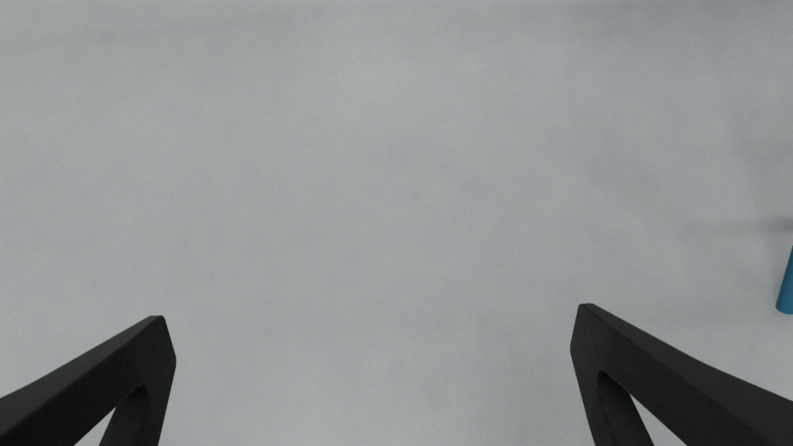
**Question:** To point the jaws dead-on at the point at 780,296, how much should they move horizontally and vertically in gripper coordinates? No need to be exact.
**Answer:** 0.27 m right, 0.15 m down.

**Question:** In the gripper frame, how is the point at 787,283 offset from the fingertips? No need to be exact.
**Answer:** 0.27 m right, 0.13 m down, 0.18 m forward.

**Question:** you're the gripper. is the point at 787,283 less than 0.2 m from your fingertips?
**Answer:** No.

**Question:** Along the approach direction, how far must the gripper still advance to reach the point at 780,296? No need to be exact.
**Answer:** Approximately 0.19 m.

